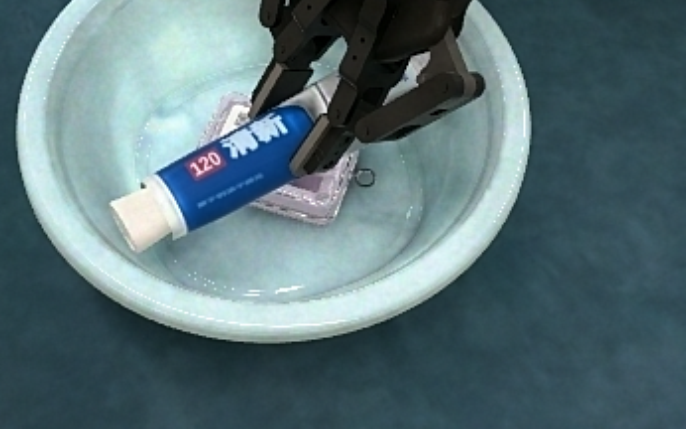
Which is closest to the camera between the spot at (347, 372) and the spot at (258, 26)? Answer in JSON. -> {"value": "spot at (347, 372)"}
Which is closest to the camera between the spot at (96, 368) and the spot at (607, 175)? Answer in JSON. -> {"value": "spot at (96, 368)"}
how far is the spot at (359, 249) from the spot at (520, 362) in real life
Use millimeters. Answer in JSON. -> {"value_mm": 107}
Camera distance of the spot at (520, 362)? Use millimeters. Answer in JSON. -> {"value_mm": 467}
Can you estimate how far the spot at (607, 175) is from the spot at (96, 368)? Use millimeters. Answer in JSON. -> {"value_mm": 314}
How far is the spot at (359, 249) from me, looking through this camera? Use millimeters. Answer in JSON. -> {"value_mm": 491}
